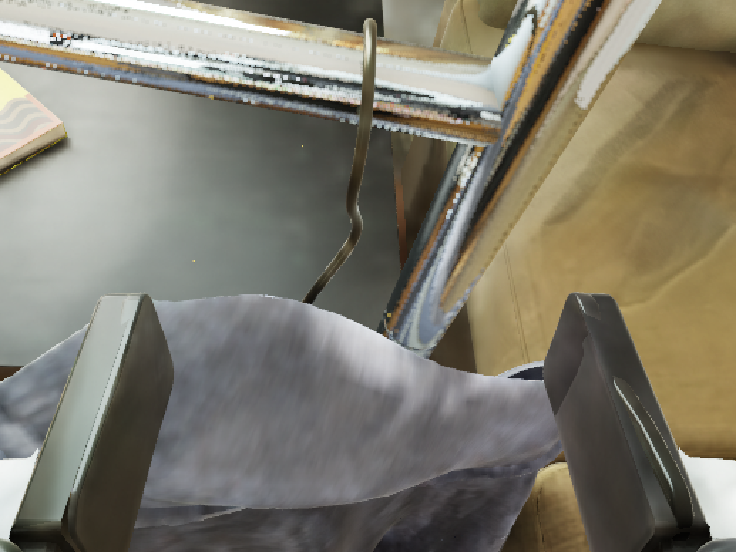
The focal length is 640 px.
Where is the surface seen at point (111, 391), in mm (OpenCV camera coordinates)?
(-34, 15, 83)

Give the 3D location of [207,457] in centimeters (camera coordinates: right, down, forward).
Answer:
(-4.3, 4.8, 17.0)

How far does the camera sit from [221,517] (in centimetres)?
23.8

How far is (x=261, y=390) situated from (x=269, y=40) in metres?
0.089

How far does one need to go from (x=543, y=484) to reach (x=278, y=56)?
18.95 inches

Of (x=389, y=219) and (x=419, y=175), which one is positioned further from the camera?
(x=419, y=175)

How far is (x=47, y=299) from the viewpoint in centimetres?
53.8

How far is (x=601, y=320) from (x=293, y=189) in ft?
1.845

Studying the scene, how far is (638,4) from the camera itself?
0.381 feet

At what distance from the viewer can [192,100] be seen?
674 millimetres

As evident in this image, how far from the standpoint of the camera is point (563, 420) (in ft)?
0.337

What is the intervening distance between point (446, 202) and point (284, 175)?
0.484 m

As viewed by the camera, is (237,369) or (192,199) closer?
(237,369)

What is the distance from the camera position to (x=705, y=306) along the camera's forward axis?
63.1cm

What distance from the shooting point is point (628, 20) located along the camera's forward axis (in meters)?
0.119

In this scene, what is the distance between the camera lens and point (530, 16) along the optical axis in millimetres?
127

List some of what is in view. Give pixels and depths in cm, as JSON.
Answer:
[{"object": "clothes rack", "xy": [470, 224], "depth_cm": 17.6}]

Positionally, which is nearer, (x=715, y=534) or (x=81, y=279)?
(x=715, y=534)
